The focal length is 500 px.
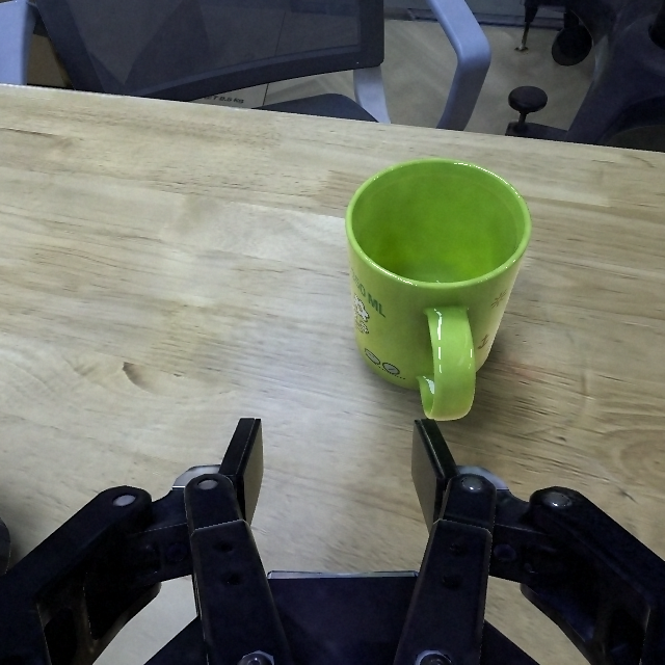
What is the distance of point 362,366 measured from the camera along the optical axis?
29.9 centimetres

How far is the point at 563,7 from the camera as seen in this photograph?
1.522 m

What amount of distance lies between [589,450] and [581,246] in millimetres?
147

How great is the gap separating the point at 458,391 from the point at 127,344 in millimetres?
216

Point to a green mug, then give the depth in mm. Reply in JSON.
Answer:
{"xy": [416, 258], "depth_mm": 310}

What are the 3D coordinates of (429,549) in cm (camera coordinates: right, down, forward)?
(1.9, 4.1, 9.5)

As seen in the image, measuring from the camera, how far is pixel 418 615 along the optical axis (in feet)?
0.262

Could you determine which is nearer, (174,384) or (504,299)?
(504,299)

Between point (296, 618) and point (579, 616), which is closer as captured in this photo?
point (296, 618)

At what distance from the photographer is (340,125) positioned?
17.17 inches

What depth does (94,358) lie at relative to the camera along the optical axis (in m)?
0.317

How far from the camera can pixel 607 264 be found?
328mm

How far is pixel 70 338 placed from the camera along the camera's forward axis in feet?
1.076

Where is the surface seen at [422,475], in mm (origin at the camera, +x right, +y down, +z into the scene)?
(27, 43, 151)

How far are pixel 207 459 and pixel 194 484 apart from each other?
0.158m

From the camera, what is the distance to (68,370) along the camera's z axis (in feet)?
1.030

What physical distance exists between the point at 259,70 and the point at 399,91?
95.9 centimetres

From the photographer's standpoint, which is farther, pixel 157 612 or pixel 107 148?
pixel 107 148
